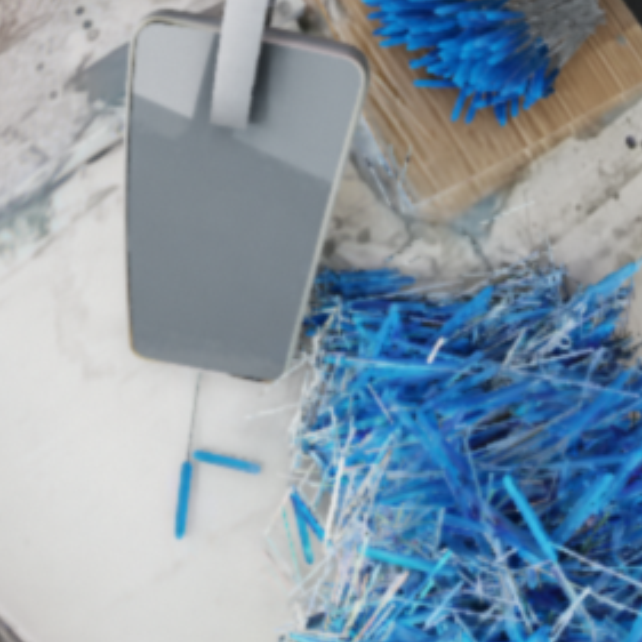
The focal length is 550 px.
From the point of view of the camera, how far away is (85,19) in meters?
0.261

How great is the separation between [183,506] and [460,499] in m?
0.146

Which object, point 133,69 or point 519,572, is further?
point 519,572

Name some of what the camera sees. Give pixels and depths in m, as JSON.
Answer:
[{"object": "grey phone", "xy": [263, 211], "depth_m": 0.197}]

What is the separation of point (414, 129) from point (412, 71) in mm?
35

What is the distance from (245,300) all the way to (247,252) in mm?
26

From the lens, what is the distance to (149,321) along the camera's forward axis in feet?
0.791

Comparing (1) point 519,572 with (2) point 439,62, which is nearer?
(1) point 519,572

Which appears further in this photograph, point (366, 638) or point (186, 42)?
point (366, 638)

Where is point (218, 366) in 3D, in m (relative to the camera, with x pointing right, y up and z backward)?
(-0.049, -0.022, -0.262)

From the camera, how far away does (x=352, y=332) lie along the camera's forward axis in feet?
0.914

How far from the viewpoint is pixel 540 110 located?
29.5cm

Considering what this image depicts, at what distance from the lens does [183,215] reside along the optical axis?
0.654ft

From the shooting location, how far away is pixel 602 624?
0.181 m

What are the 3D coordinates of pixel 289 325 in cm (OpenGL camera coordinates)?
(-1.4, -0.2, -23.9)

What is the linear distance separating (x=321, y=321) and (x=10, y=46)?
240mm

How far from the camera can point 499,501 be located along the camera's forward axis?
227 millimetres

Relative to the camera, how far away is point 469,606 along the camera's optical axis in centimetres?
20.1
